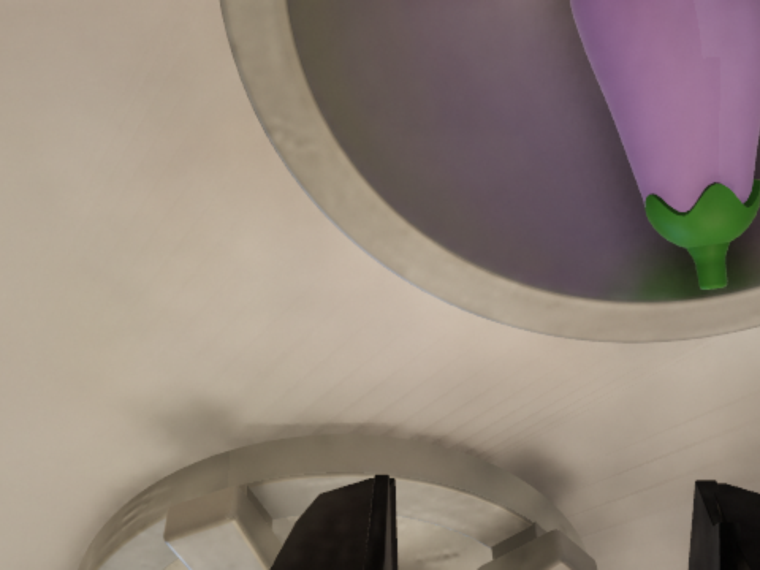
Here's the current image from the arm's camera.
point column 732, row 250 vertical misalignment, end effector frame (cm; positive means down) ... -2.6
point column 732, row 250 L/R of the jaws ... right
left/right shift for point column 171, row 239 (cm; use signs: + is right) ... -6.8
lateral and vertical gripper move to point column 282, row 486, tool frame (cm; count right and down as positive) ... [-5.2, 2.2]
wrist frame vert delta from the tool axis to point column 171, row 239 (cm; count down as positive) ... -3.6
